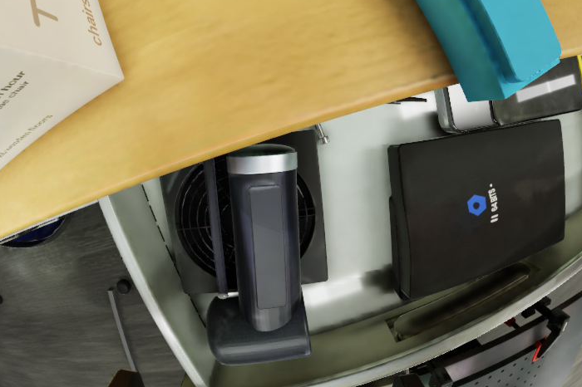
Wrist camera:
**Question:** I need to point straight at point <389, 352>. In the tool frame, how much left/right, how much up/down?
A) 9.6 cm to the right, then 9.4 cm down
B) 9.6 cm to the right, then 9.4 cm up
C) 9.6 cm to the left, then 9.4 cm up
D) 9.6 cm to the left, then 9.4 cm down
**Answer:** A) 9.6 cm to the right, then 9.4 cm down

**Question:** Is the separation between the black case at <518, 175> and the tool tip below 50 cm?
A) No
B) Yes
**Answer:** B) Yes

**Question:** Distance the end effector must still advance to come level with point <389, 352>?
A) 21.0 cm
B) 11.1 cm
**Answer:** B) 11.1 cm

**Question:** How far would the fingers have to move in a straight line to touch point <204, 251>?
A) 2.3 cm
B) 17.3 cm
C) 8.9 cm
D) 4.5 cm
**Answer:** B) 17.3 cm

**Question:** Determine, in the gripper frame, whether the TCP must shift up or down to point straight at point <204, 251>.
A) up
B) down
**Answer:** B) down

